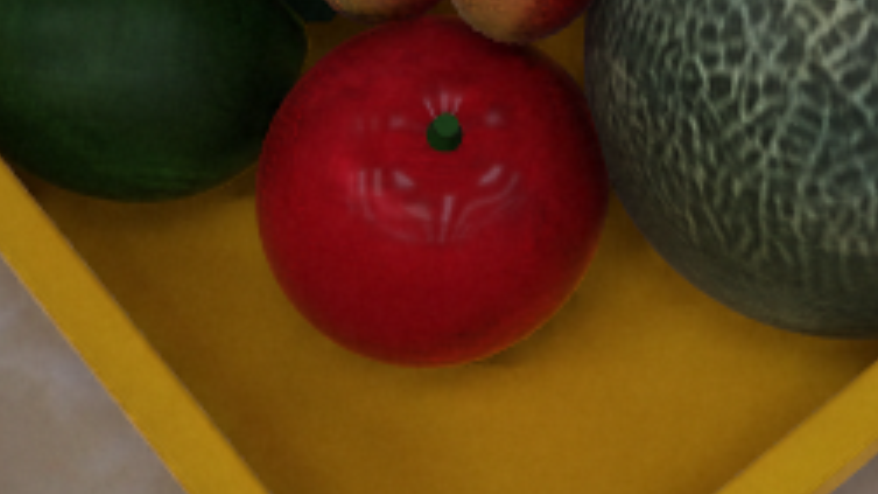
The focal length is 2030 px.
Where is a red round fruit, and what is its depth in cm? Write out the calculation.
Pixel: (456, 134)
Endpoints: (255, 190), (608, 190)
Size in the image = 608 − 255 = 353 px
Actual size ≈ 7.8 cm
Distance from the camera = focal length × actual size ÷ size in the image = 2030 × 7.8 ÷ 353 = 44.9 cm
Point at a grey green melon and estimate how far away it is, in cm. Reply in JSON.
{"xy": [837, 43], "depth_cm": 38.5}
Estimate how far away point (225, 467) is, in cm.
40.0
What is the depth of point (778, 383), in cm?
46.6
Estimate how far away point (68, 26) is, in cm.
45.5
